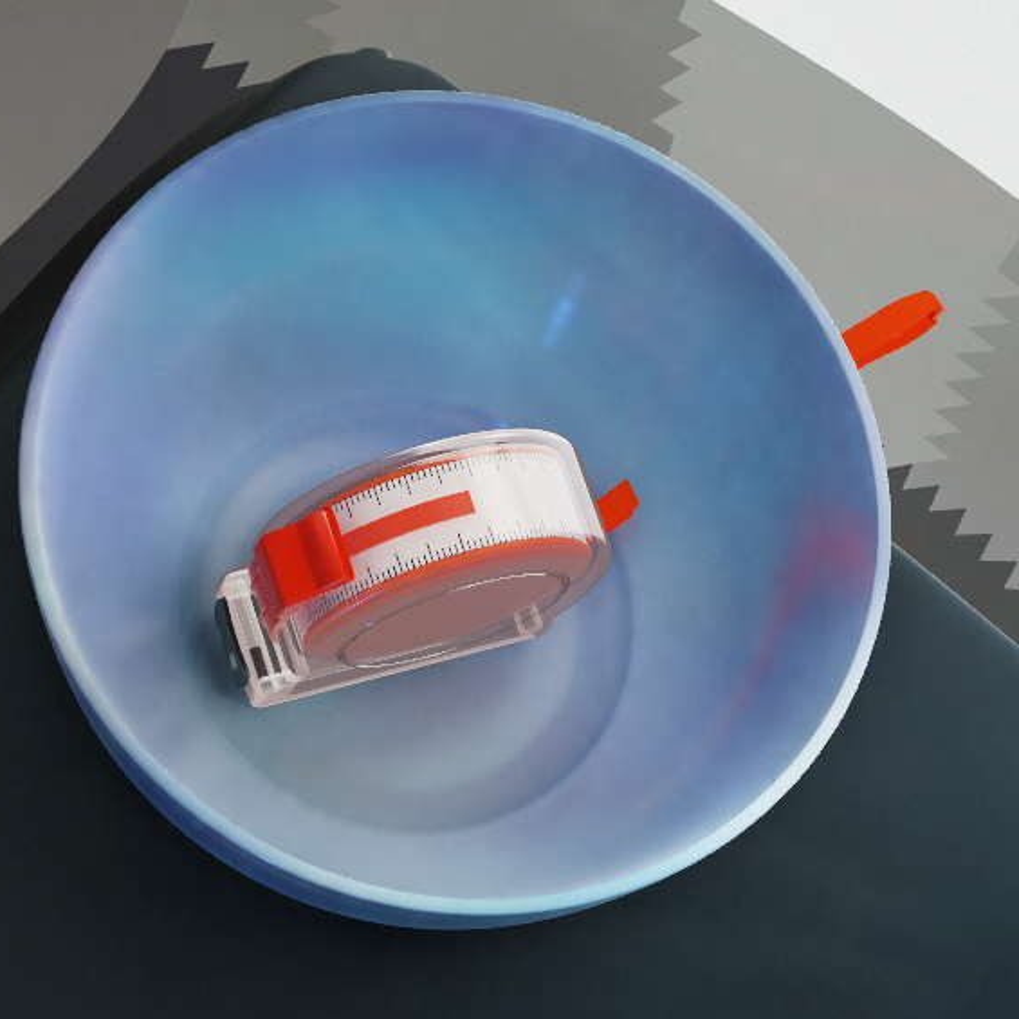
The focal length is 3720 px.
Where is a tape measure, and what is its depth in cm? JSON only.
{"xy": [440, 552], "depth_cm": 62.3}
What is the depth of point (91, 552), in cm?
65.8
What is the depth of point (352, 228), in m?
0.676
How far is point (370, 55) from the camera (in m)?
0.734
